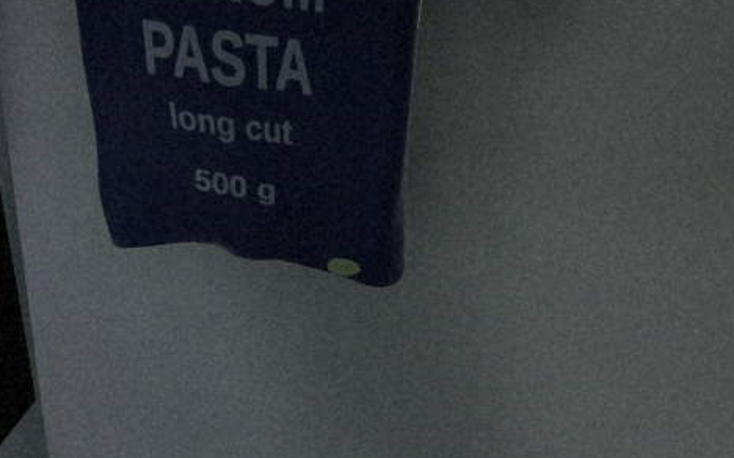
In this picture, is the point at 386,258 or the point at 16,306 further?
the point at 386,258

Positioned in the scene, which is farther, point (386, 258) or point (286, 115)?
point (386, 258)

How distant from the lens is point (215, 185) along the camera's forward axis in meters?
0.204

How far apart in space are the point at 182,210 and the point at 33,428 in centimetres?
17.7

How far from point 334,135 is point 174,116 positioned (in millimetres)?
34

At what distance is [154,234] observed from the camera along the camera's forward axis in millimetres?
218

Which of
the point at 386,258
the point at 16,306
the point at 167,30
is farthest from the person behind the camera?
the point at 386,258

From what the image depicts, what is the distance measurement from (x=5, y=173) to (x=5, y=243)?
0.616ft

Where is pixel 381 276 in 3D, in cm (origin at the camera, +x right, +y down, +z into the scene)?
(0.3, 1.1, 21.3)

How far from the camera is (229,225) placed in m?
0.210

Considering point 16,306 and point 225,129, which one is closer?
point 16,306

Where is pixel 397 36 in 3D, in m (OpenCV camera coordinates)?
(0.006, -0.036, 0.175)

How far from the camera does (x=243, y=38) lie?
181 mm

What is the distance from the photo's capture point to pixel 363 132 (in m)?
0.188

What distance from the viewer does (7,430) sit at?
0.306 ft

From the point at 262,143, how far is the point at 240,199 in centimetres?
1.6

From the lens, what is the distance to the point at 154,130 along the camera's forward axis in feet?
0.651

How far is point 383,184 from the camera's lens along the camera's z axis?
19.6 centimetres

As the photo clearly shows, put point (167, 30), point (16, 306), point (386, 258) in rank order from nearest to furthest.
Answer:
point (16, 306)
point (167, 30)
point (386, 258)

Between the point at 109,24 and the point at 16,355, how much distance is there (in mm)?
105

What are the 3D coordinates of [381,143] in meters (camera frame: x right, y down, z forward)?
(0.003, -0.017, 0.189)

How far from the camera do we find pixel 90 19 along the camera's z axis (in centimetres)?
18.5
